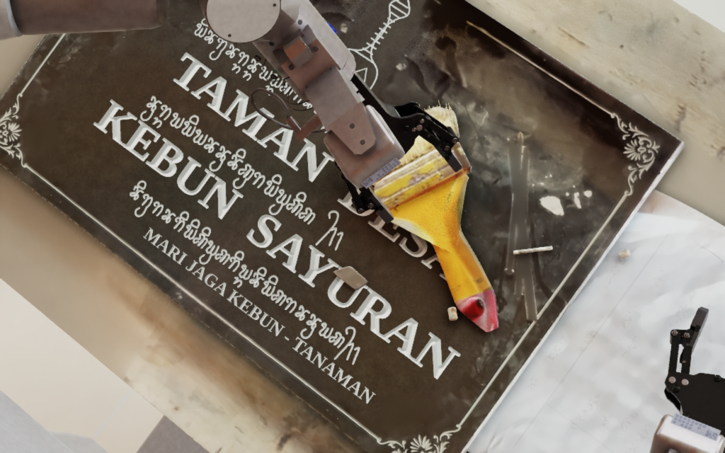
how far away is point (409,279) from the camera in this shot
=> 1.35 m.
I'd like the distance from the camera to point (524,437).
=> 1.31 m.
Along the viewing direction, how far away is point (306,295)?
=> 1.37 m.
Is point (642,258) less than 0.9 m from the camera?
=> No.
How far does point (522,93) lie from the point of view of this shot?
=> 1.36 m.
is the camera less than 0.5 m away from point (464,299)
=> No.
